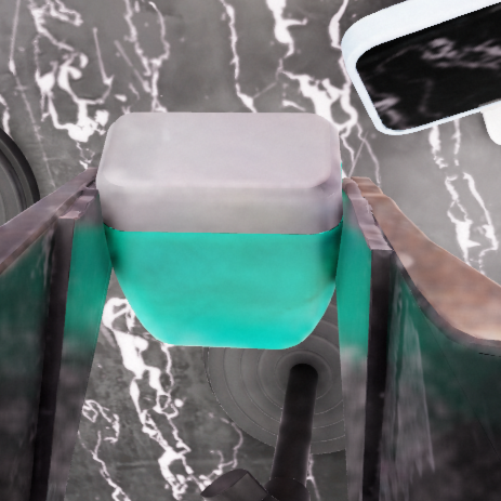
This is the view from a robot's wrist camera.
### how far away is the teal grey block located at (208, 250) from the camera in this shot
Measure in inches. Just the number.
5.6

### Any idea how wide the teal grey block located at (208, 250) is, in inches? Just the number.
1.6

